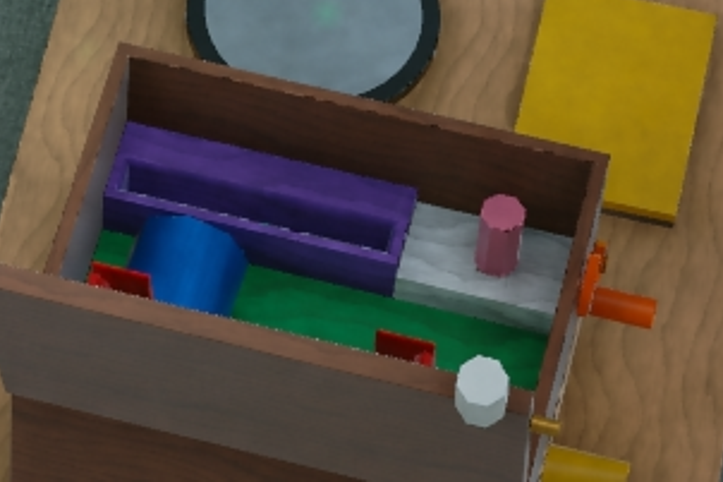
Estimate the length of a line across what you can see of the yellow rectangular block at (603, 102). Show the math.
Physical span ≈ 4.8 cm
Edge pixels: (524, 86), (695, 122)
Span in pixels = √((695 - 524)² + (122 - 86)²) = 175 px
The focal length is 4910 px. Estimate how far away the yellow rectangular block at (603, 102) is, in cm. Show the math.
Depth = focal length × physical span / span in pixels = 4910 × 4.8 / 175 = 134.7 cm
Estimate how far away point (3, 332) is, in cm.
117.7
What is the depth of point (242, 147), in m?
1.31
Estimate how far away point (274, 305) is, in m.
1.30
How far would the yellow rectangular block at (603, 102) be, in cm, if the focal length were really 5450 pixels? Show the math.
Depth = focal length × physical span / span in pixels = 5450 × 4.8 / 175 = 149.5 cm
